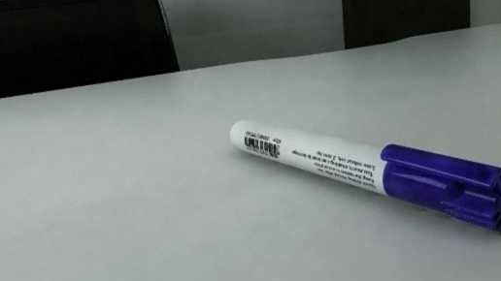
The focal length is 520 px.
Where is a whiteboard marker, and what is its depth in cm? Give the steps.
Location: (285, 146)
Edges: (306, 170), (317, 133)
Size in pixels = √((317 - 306)² + (170 - 133)²) = 39 px
Real size ≈ 1.5 cm
Depth = focal length · real size / size in pixels = 520 · 1.5 / 39 = 20.0 cm
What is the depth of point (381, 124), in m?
0.27
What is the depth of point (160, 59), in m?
0.65
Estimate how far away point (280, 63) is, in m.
0.56
